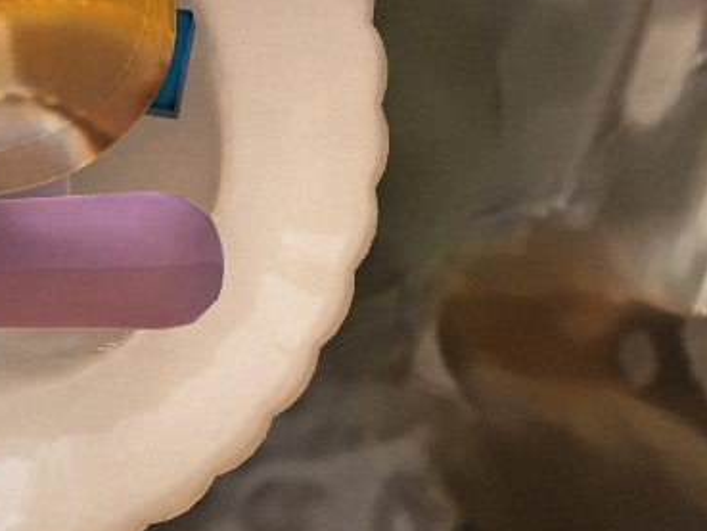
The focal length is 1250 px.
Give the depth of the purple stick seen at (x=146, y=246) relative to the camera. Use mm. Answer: The purple stick seen at (x=146, y=246) sits about 164 millimetres away.
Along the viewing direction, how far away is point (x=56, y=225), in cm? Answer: Depth: 16.7 centimetres.
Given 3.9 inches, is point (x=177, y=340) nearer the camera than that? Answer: No
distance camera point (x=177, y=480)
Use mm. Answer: Maybe 201 millimetres.
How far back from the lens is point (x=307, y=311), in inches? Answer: Maybe 7.9 inches.
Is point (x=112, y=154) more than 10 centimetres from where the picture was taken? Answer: Yes
